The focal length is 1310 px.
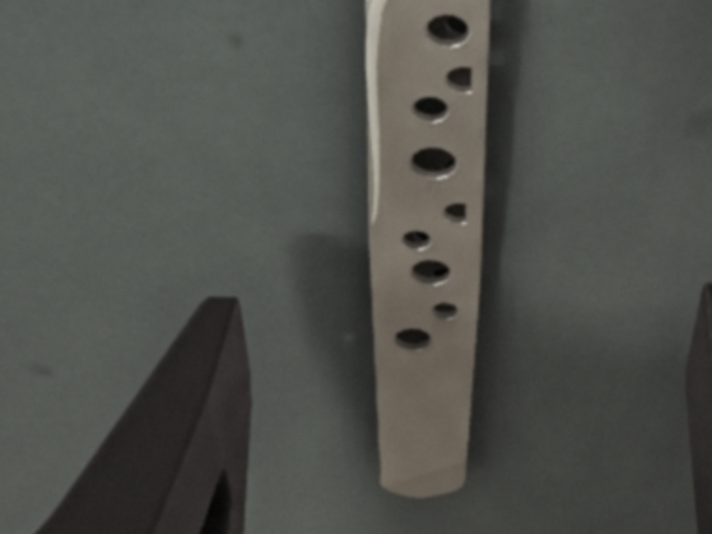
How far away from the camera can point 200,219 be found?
0.14 meters

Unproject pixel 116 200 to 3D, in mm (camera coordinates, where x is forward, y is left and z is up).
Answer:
(134, 24, 7)

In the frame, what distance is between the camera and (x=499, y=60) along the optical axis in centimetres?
11.8

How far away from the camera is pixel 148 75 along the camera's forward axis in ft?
0.40

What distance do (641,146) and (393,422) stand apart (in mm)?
46

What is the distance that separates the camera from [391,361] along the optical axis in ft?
0.46

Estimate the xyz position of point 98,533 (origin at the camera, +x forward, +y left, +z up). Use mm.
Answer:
(88, 17, -17)

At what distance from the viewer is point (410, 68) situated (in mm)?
107

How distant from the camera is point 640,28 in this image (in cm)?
11.5

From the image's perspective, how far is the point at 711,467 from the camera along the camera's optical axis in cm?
11.3

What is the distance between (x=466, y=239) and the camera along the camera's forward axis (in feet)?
0.41

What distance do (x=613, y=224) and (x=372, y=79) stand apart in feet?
0.12
